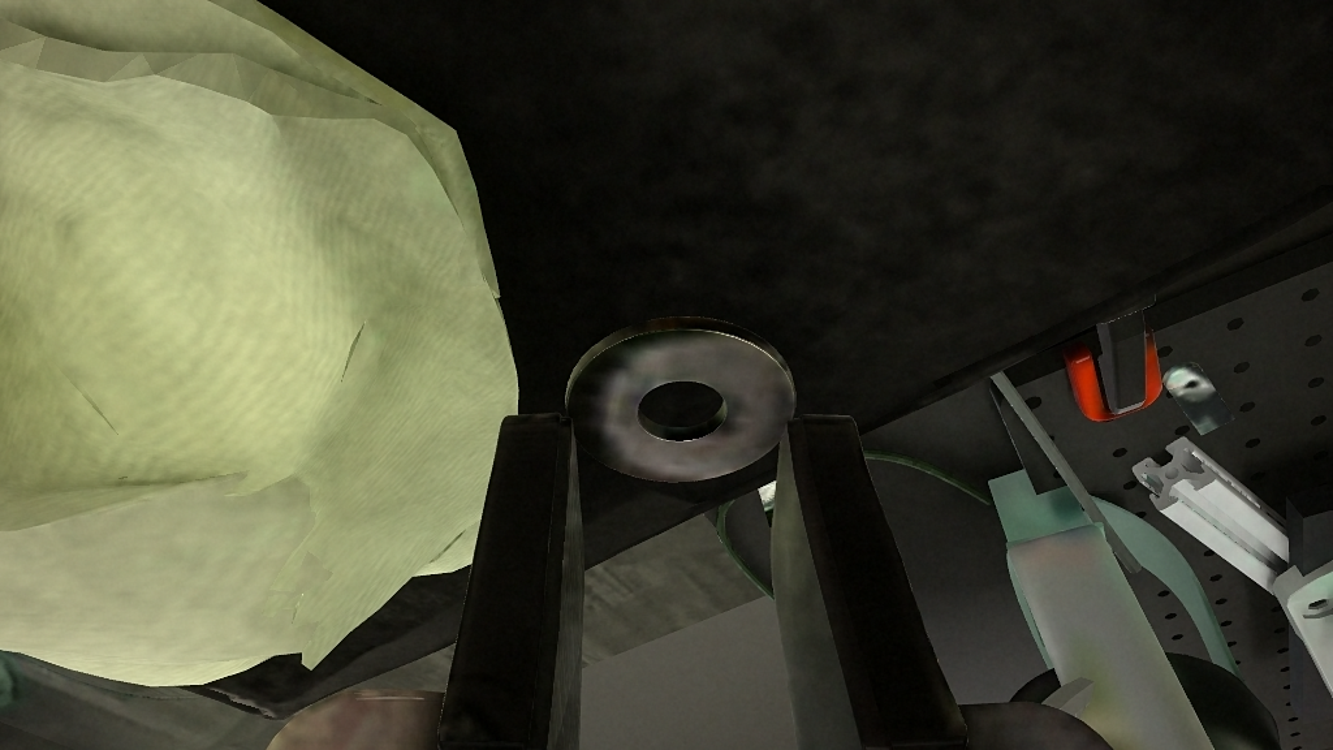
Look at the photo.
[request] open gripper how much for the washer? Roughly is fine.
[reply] Something like 2 centimeters.
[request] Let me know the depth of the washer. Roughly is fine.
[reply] The camera is 8 centimeters from the washer.
